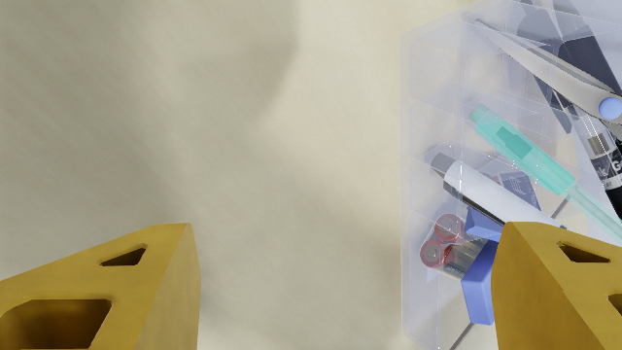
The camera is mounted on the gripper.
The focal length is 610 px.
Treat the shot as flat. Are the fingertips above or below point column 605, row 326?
above

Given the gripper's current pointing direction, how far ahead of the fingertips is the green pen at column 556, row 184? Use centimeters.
about 13.2 cm

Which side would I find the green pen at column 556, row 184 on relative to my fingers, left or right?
right

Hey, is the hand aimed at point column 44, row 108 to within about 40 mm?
no

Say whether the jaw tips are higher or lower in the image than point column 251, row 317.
higher

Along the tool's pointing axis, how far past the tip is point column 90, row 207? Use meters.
about 0.065 m

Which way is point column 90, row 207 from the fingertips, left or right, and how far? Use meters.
0.069 m left

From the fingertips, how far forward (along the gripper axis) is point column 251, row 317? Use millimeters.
about 83 mm

